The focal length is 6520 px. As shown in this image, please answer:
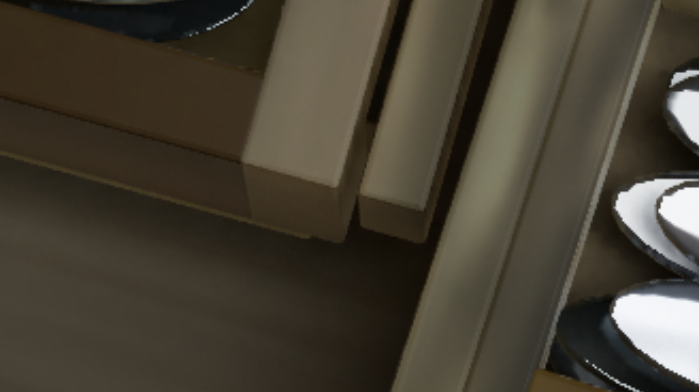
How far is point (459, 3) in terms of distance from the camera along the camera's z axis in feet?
2.855

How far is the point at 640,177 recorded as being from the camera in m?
0.912

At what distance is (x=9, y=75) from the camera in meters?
0.870

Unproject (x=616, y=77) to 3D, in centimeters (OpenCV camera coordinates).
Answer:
(3.6, -1.6, 86.9)

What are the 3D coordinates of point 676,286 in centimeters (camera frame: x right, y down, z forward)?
(4.5, 1.2, 89.8)

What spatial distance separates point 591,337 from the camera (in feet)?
2.957

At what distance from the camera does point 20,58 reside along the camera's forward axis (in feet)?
2.854

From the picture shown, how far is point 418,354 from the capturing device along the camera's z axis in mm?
864

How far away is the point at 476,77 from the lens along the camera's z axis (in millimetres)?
936

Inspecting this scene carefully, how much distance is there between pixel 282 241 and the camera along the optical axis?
0.933m

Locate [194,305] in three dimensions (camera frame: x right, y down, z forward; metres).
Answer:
(-0.022, 0.016, 0.932)

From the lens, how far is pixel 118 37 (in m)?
0.870
